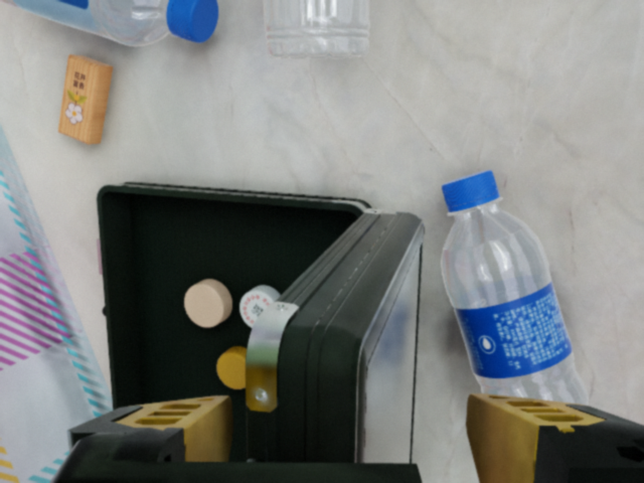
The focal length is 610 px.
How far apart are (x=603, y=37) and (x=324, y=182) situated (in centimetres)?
18.6

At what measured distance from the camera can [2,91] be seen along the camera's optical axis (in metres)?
0.502

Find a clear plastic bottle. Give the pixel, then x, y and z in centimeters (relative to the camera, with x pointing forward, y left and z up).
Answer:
(502, 352), at (33.7, -9.9, -6.1)

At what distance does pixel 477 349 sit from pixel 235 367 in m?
0.188

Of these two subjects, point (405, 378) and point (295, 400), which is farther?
point (405, 378)

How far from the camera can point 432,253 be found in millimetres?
398

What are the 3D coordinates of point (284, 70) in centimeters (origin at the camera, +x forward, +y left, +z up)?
(40.9, 2.5, 11.3)

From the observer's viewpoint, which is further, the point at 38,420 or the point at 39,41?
the point at 38,420

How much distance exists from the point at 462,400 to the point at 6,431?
0.353 meters

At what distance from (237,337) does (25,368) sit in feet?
0.639

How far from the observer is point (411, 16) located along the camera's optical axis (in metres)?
0.371

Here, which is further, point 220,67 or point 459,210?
point 220,67

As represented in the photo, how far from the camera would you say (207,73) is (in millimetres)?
430

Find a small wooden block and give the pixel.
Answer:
(90, 121)

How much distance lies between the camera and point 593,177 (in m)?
0.353

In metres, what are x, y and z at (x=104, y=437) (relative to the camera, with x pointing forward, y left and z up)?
(0.128, 0.045, -0.041)

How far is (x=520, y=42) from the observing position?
1.155 feet

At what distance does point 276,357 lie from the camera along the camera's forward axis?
174mm

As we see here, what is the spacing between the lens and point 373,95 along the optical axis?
0.390m
